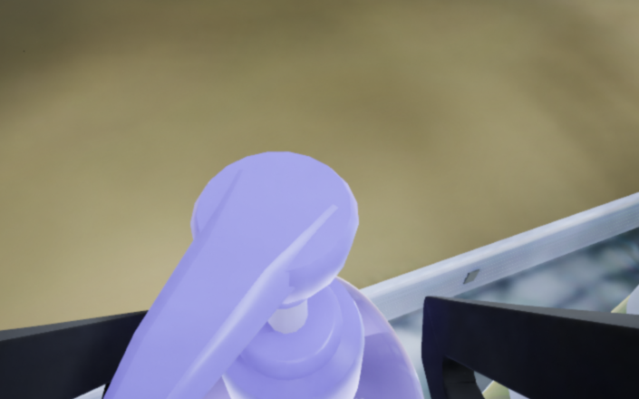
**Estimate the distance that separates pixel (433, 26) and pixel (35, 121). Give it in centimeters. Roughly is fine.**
It comes to 31 cm.

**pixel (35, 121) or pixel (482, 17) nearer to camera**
Pixel (35, 121) is the nearer one.

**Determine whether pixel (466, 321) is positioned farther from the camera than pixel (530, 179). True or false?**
false

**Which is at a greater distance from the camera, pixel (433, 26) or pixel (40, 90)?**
Looks like pixel (433, 26).

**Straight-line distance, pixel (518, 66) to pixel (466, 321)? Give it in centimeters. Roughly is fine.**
Just about 32 cm.

